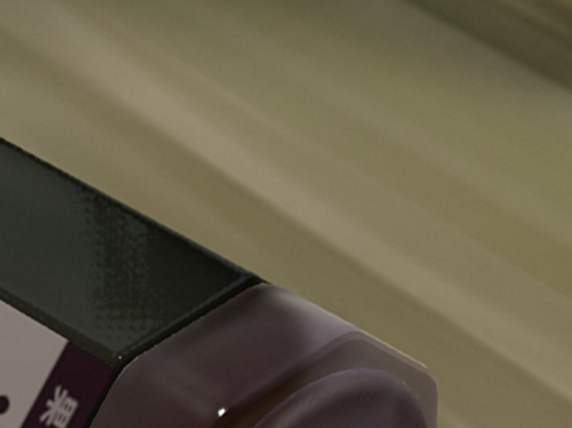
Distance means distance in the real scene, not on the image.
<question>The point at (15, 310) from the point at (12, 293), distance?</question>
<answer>0.3 cm.</answer>
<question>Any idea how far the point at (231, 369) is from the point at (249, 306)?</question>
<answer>1.6 cm.</answer>
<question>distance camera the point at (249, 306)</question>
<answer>35.9 cm.</answer>
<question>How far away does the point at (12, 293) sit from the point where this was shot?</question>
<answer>36.3 cm.</answer>
